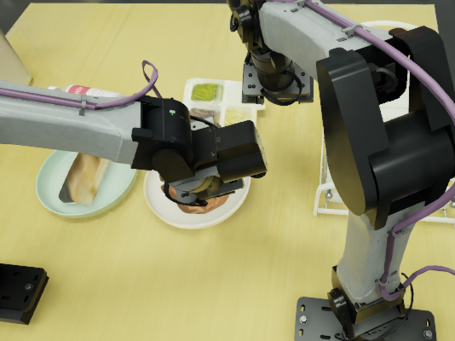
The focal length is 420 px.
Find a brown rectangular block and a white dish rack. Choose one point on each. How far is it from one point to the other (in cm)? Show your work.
Brown rectangular block: at (91, 173), depth: about 83.6 cm
White dish rack: at (330, 189), depth: about 72.5 cm
Difference across the image: about 45.3 cm
Depth difference = 83.6 - 72.5 = 11.1 cm
Total distance = sqrt(difference across the image^2 + depth difference^2) = sqrt(45.3^2 + 11.1^2) = 46.6 cm
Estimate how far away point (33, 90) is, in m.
0.425
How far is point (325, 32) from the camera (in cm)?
35.7
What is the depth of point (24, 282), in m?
0.695
